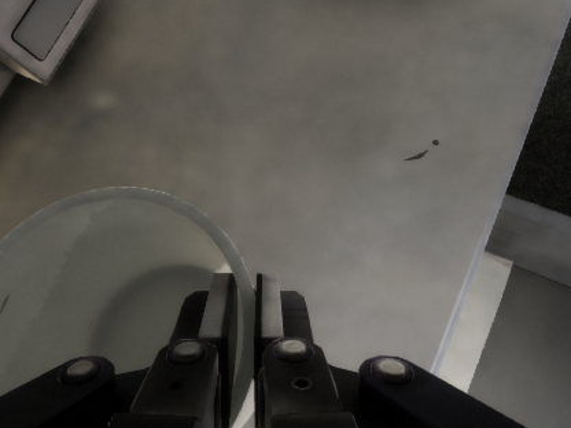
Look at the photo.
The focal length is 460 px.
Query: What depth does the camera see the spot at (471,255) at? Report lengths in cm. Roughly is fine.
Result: approximately 23 cm
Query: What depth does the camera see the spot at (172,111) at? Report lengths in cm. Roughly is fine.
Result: approximately 27 cm
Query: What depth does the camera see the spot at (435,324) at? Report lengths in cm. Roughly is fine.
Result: approximately 22 cm
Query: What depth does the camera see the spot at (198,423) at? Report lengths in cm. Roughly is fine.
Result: approximately 7 cm
